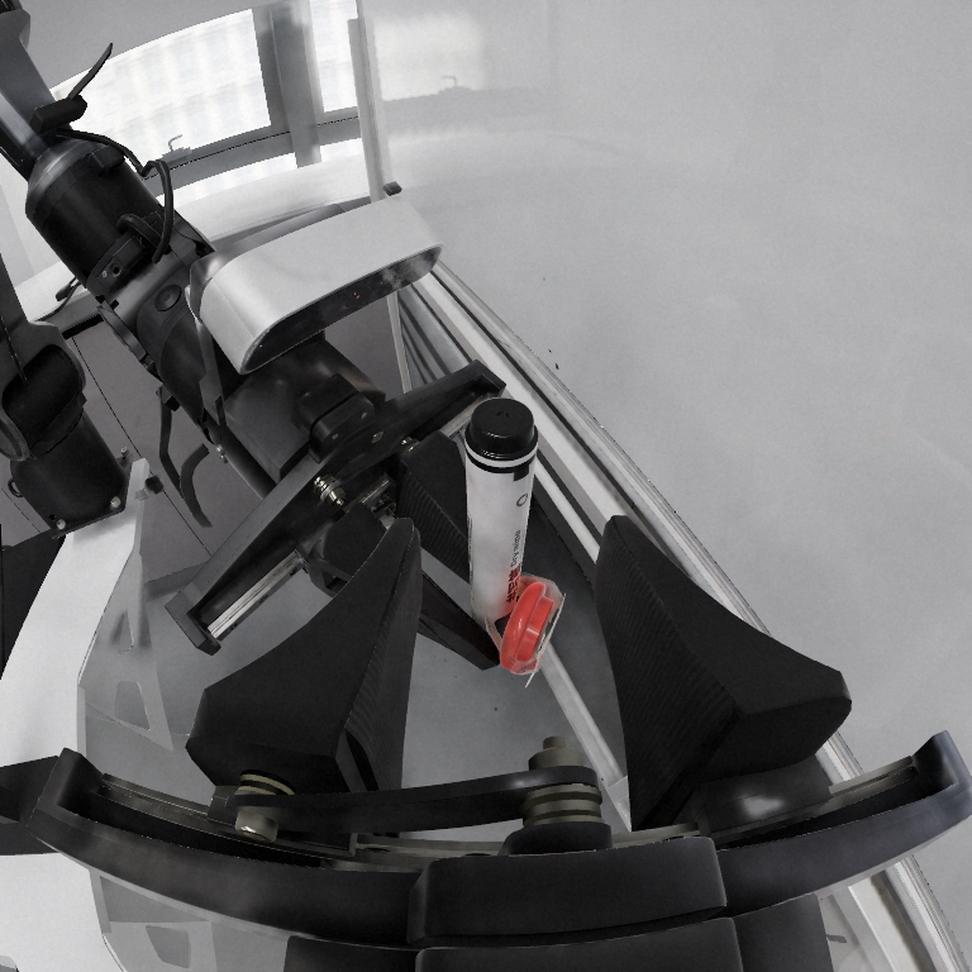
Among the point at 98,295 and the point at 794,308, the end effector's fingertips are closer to the point at 794,308.
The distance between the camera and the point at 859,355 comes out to 4.3 inches.
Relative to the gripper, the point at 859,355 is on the right.
